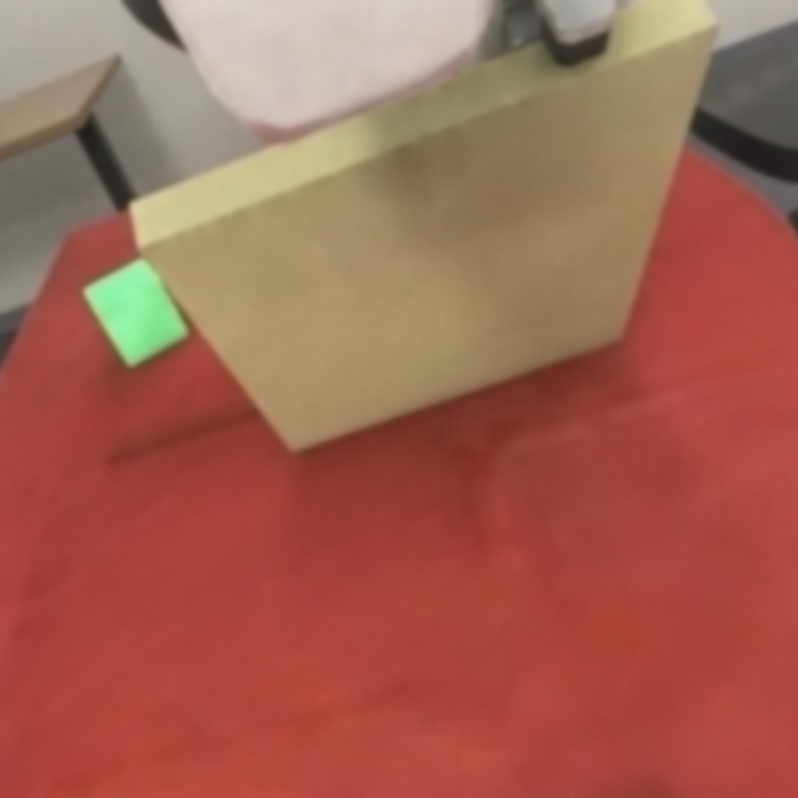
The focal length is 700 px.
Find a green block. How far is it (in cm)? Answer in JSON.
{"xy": [139, 315], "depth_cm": 57.6}
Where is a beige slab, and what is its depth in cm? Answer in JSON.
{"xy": [469, 252], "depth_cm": 29.2}
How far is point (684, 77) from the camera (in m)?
0.236
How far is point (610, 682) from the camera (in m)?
0.270
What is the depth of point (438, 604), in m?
0.321
